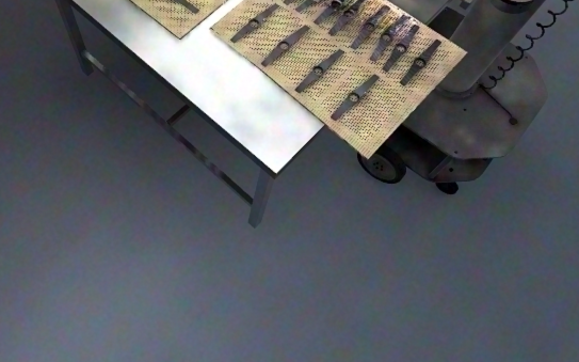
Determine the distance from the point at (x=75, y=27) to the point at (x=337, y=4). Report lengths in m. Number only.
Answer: 1.02
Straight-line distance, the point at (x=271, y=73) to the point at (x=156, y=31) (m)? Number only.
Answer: 0.39
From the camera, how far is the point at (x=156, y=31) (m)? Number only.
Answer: 1.49
